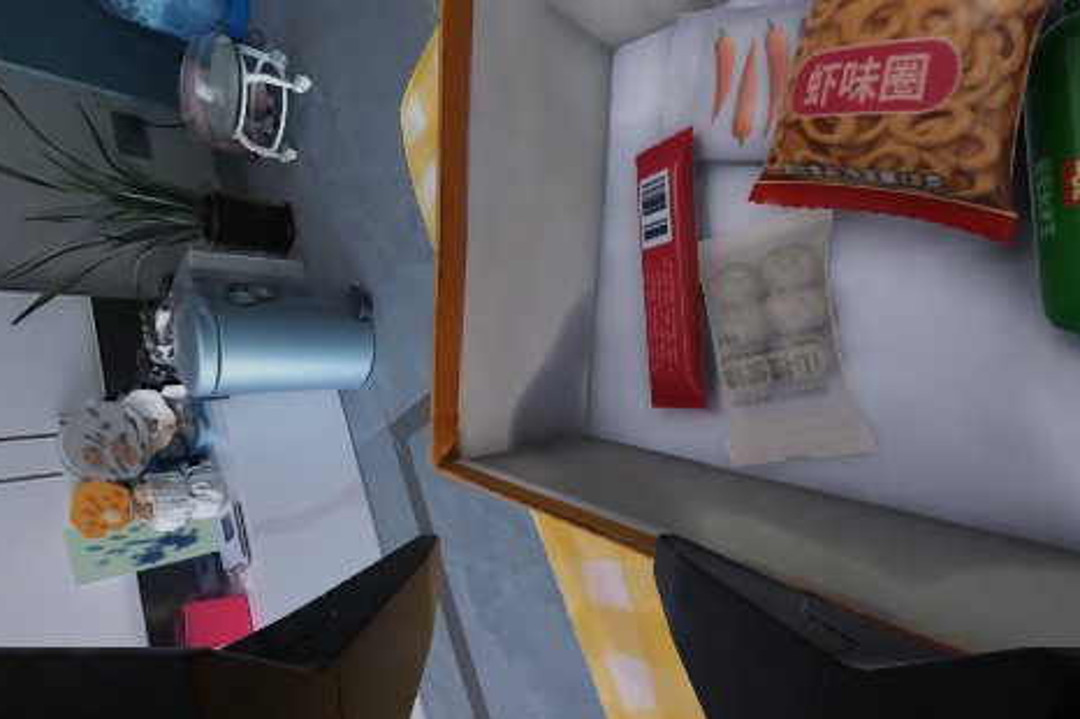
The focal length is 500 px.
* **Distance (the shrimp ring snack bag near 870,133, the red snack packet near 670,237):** 86 mm
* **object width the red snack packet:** 26 mm
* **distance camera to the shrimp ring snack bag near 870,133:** 143 mm
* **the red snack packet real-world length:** 121 mm
